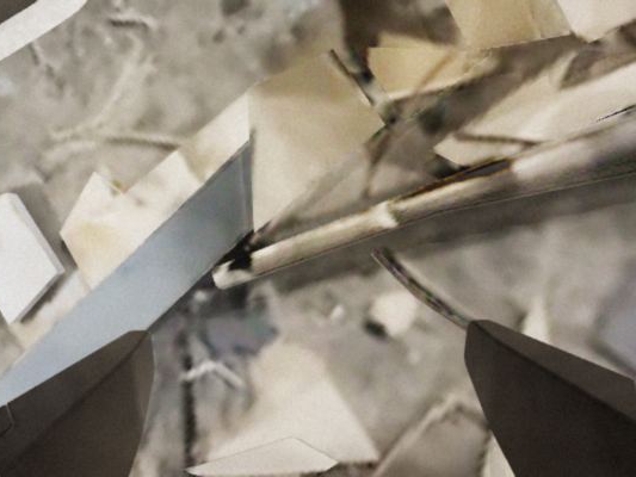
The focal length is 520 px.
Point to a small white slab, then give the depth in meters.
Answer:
(28, 260), 0.165 meters

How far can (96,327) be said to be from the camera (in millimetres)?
166

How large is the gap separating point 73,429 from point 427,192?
11.8 centimetres

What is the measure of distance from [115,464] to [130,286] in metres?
0.09

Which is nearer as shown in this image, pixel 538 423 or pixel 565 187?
pixel 538 423

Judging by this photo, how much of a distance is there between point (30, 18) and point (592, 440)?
0.657ft

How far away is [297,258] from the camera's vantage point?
15.9 cm

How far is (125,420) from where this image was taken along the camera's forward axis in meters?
0.09

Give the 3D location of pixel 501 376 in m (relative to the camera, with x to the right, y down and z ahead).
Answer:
(0.033, 0.025, 0.096)

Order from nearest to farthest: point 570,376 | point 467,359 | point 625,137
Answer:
point 570,376 → point 467,359 → point 625,137

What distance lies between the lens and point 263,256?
0.16 meters

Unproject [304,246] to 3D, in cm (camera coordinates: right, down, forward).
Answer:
(-0.4, 0.2, 15.9)

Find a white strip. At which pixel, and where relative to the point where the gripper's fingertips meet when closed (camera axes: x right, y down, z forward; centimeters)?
(38,12), offset (-9.5, -10.2, 6.4)

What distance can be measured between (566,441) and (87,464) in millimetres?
72

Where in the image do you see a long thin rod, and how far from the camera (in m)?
(566, 162), 0.156 m

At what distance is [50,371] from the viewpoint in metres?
0.17

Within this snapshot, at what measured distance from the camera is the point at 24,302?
16.5 cm

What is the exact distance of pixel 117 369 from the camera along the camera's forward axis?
8.5 centimetres

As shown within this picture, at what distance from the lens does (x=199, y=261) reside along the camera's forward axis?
0.540 ft

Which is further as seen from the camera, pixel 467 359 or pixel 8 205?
pixel 8 205
